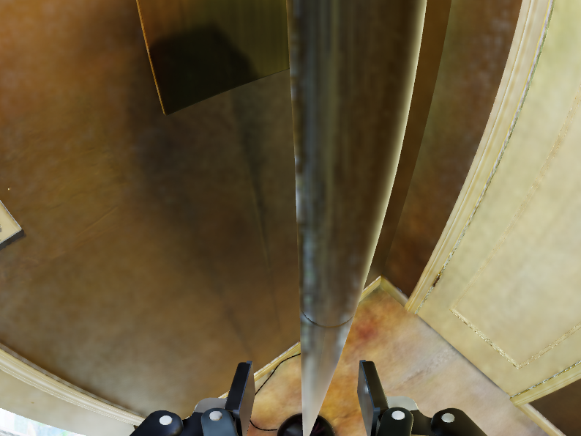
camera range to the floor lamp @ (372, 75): 3.0 centimetres
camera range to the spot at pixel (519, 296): 86.7 centimetres
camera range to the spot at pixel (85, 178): 36.3 centimetres
